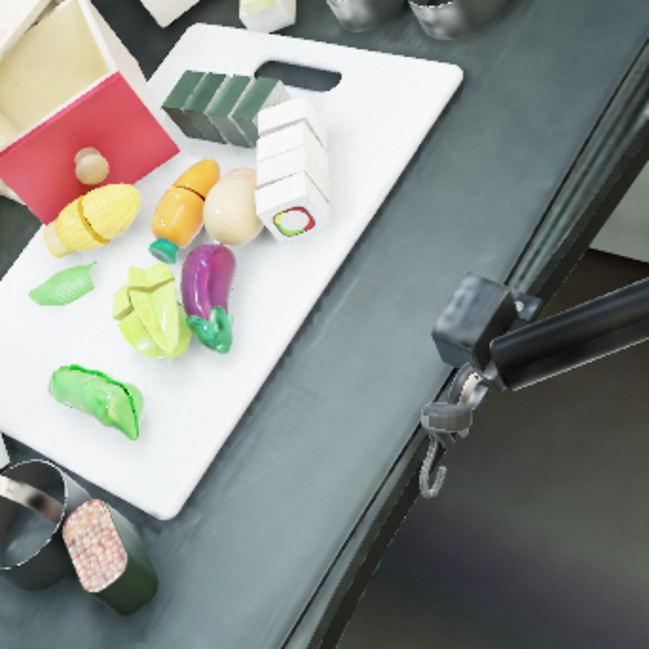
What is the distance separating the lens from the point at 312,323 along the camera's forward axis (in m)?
0.853

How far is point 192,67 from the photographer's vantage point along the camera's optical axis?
1.046 meters

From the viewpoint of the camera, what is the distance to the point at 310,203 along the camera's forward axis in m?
0.861

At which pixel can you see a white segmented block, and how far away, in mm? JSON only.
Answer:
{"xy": [285, 205], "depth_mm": 860}

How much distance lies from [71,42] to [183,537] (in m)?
0.433

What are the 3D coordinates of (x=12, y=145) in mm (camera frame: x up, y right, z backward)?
(127, -221, -939)

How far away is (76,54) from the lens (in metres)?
1.046

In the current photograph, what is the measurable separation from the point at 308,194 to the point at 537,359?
0.315m

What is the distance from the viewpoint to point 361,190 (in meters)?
0.887

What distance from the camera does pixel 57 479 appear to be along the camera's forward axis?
867mm

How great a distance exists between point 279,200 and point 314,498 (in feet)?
0.652

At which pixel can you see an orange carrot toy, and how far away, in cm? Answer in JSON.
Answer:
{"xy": [181, 211], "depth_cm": 91.2}

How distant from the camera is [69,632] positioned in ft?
2.637

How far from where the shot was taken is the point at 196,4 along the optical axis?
110.5 cm

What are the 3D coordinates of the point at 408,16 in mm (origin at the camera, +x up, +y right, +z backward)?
(223, 61, -975)
